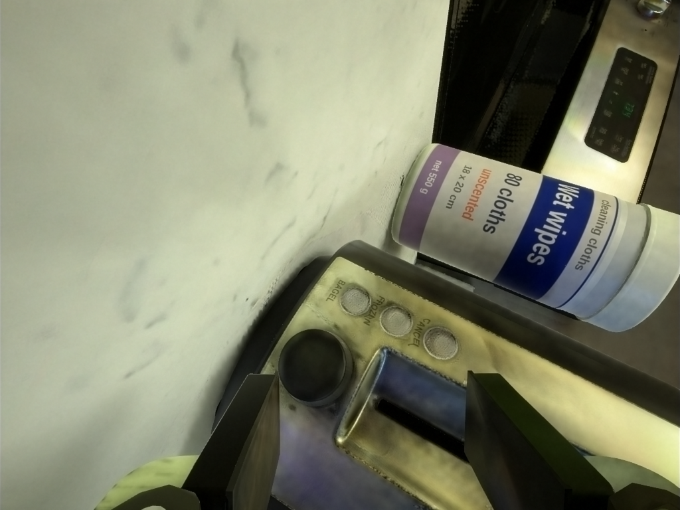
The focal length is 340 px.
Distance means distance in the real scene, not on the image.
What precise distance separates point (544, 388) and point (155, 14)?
16.4cm

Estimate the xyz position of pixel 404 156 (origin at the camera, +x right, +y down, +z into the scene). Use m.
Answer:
(0.053, -0.081, 0.280)

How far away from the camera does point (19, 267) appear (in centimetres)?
6.7

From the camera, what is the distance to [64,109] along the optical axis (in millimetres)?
63

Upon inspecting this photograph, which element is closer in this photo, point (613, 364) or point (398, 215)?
point (613, 364)

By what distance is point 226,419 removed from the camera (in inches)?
2.45

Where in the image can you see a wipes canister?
(511, 234)

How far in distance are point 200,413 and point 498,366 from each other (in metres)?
0.129

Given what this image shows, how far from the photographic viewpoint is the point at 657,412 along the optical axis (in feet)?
0.414

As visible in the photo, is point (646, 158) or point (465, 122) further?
point (646, 158)

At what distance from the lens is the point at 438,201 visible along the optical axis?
0.296m

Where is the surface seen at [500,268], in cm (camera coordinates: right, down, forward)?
(13.9, 1.2, 29.4)

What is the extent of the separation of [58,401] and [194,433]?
0.081m

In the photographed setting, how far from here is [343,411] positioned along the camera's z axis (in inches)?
5.13

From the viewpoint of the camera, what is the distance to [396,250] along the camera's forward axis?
414mm

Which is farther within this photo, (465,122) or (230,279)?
(465,122)

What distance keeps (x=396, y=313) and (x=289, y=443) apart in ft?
0.218

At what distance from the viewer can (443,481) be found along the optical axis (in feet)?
0.407
